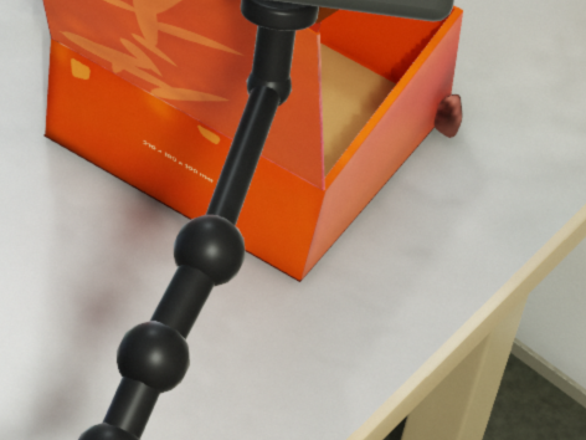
the point at (x=401, y=409) z distance from camera (m)	1.73
distance the point at (x=32, y=36) to the point at (x=493, y=235) (m)	0.35
the point at (x=32, y=36) z distance from camera (m)	1.88
the point at (x=493, y=235) range from camera (m)	1.81
depth offset the point at (x=461, y=177) relative to the point at (x=184, y=302) (m)	0.56
the point at (x=237, y=380) camera distance (m)	1.71
the point at (x=495, y=128) observed depth (m)	1.88
